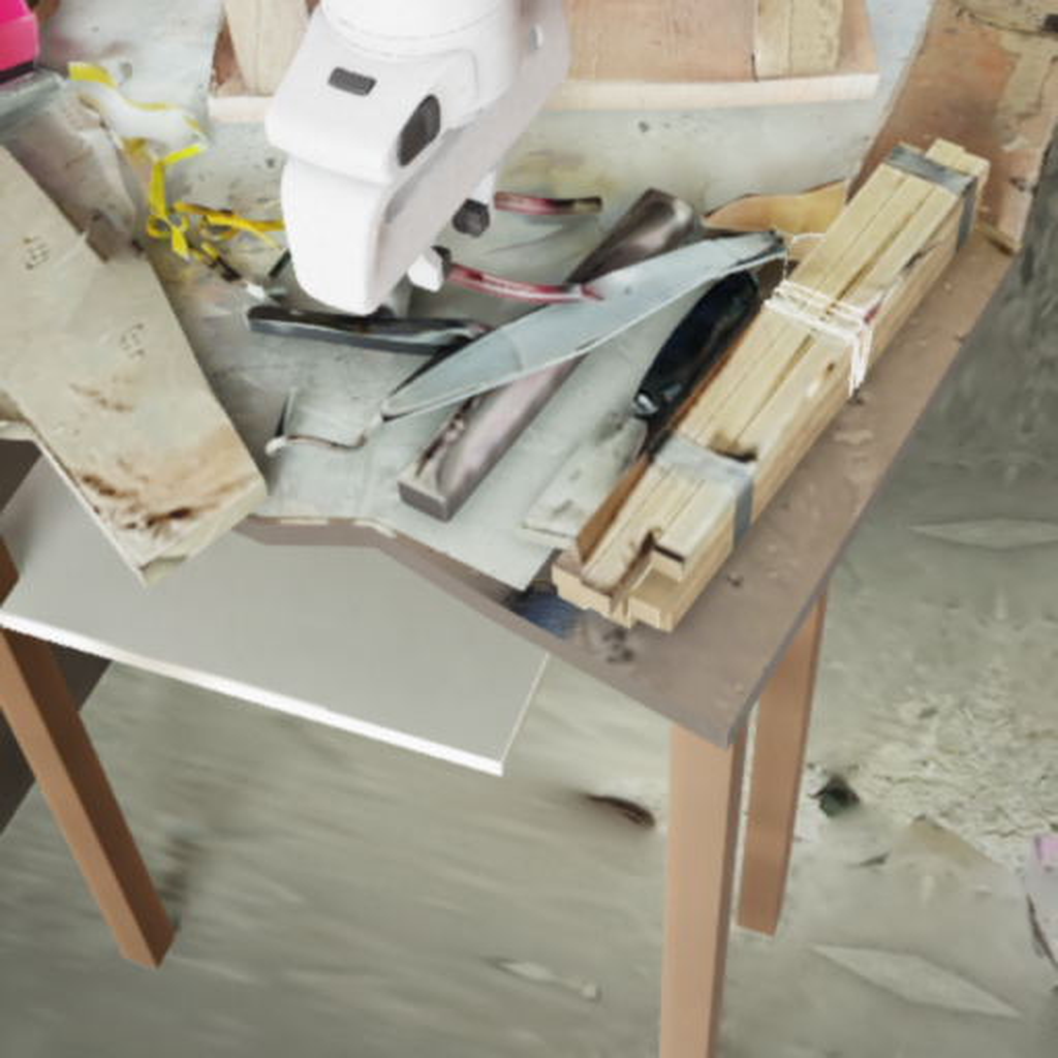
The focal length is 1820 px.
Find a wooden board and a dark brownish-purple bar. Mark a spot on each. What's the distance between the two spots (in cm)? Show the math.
Wooden board: at (58, 387), depth ≈ 90.9 cm
Dark brownish-purple bar: at (476, 416), depth ≈ 87.4 cm
Offset across the image ≈ 21.0 cm
Depth offset = 90.9 - 87.4 = 3.5 cm
Distance = √(offset across the image² + depth offset²) = √(21.0² + 3.5²) = 21.3 cm
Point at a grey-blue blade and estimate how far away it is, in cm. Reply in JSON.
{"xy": [457, 377], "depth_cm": 88.6}
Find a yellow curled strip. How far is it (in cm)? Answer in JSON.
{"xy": [96, 71], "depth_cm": 107.7}
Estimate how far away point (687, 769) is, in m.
1.013
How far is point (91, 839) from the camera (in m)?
1.478
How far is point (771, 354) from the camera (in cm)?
86.1
